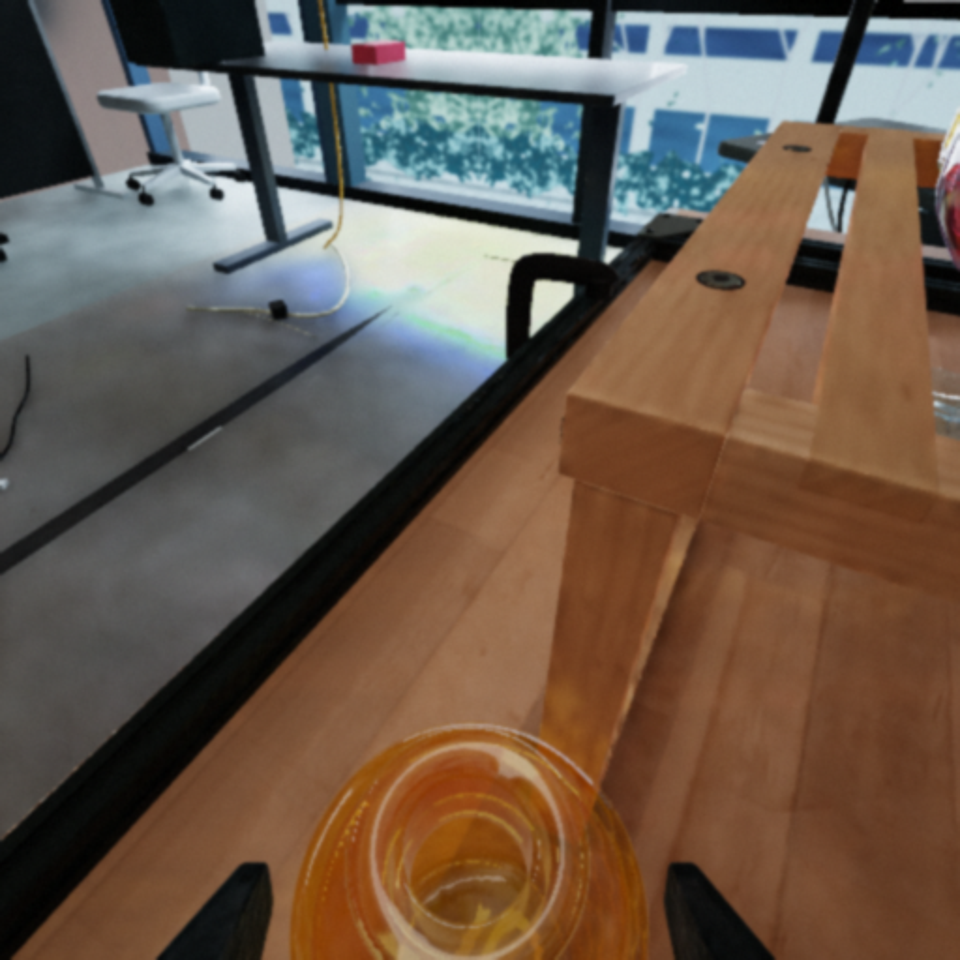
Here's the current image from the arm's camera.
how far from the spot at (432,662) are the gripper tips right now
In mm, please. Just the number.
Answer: 148
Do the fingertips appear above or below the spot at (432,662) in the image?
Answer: below
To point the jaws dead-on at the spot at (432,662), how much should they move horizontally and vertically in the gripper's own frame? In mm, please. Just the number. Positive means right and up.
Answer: [-18, -53]
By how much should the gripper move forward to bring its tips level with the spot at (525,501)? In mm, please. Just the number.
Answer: 227
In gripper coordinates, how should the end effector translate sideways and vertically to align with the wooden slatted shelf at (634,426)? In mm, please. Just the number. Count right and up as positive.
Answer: [+25, +75]
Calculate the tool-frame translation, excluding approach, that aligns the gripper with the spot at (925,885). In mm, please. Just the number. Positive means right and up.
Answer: [+141, -83]
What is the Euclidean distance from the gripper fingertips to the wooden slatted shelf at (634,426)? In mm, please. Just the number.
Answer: 80
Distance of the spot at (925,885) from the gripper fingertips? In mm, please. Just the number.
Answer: 176
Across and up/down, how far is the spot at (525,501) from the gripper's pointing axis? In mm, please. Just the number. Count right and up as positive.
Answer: [+27, -16]
